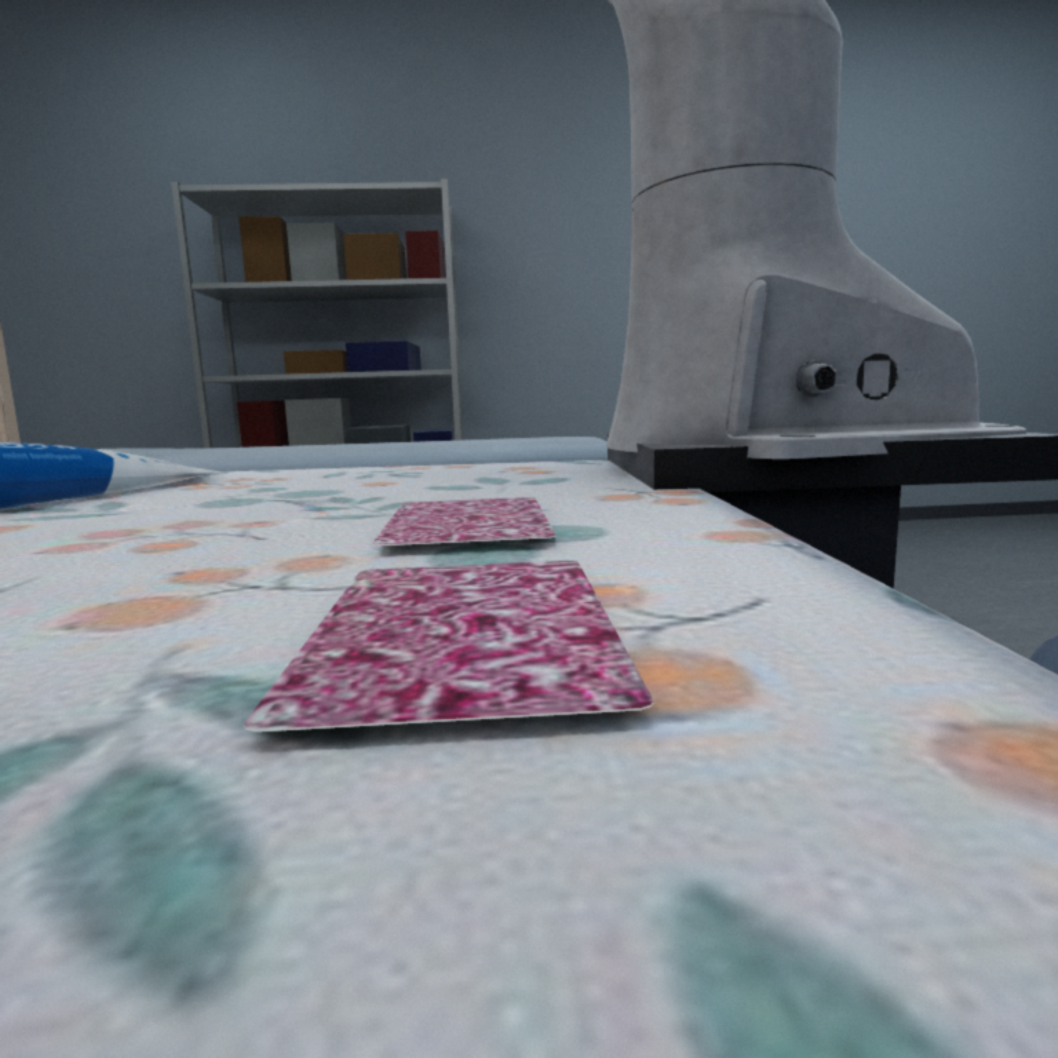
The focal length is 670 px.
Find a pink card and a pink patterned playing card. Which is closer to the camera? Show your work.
Pink card: at (375, 642), depth ~ 12.1 cm
Pink patterned playing card: at (431, 529), depth ~ 22.5 cm
Depths: 12.1 < 22.5
Closer to the camera: pink card
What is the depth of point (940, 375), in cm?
35.1
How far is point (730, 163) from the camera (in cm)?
33.0
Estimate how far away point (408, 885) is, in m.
0.065
